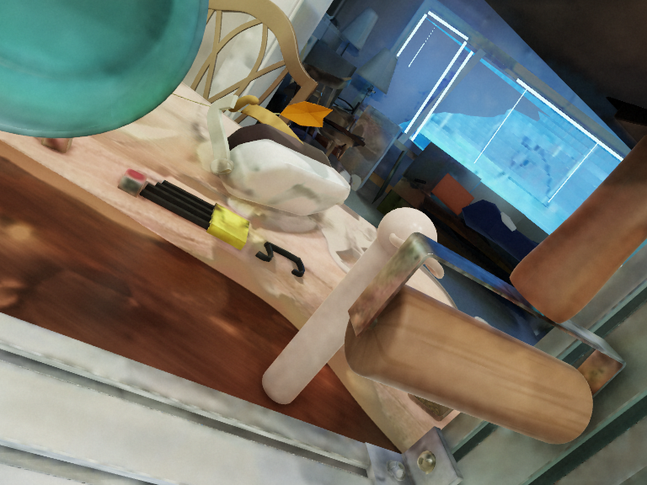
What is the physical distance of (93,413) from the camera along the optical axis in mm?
183

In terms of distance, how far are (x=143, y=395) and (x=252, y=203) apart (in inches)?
15.35

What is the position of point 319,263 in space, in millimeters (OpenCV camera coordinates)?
(-5, 28, 555)

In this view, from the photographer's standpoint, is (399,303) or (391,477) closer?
(399,303)

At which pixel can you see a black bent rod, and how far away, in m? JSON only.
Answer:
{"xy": [270, 246], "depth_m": 0.497}

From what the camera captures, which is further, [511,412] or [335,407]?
[335,407]

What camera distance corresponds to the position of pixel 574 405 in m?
0.185

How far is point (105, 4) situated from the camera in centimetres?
10.9

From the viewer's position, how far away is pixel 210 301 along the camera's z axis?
0.361 meters

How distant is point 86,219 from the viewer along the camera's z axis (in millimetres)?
347

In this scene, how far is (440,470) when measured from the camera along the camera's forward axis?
0.253m

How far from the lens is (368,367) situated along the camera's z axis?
6.07 inches

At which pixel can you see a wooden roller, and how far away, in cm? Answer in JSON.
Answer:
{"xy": [537, 385], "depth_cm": 17.6}

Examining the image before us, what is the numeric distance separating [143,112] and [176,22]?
26mm

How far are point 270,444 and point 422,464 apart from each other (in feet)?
0.316

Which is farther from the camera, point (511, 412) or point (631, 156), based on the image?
point (511, 412)

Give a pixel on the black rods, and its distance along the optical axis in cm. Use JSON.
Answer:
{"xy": [173, 195], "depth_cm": 45.1}

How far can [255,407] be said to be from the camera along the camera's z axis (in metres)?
0.240

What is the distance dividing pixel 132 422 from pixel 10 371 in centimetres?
5.3

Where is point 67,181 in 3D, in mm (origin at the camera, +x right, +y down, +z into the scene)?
(-221, -53, 371)
